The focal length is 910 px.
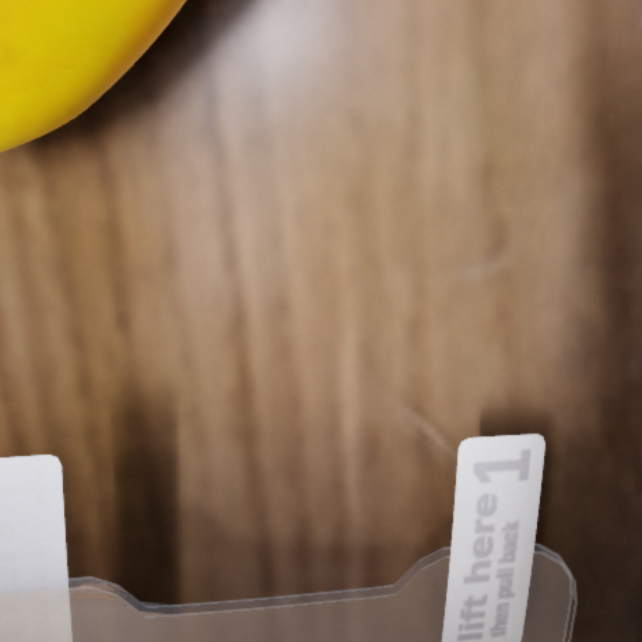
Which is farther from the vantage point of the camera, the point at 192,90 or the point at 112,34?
the point at 192,90

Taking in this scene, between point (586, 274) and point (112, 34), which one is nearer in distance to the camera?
point (112, 34)

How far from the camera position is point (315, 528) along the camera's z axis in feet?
0.39

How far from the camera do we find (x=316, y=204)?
0.10 metres

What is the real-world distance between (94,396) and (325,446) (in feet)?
0.10

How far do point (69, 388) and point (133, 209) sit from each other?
26 mm

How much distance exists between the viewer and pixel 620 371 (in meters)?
0.11

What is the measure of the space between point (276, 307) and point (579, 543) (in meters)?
0.05

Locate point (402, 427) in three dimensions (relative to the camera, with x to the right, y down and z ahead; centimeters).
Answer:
(1.0, 1.3, 11.4)

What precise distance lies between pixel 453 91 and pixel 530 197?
0.049 feet

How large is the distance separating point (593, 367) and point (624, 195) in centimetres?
2.1

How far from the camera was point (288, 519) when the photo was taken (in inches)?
4.72

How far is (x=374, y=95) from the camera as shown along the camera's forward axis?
100 millimetres

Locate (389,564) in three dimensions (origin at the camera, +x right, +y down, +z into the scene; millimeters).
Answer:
(9, 31, 120)

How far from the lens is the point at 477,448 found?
0.319ft

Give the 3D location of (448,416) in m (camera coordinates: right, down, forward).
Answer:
(0.015, 0.011, 0.112)

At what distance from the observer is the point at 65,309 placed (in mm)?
113

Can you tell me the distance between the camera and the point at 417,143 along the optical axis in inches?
3.98

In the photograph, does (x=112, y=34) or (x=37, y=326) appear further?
(x=37, y=326)

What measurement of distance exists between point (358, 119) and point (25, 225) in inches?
1.68

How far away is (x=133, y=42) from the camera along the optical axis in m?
0.08
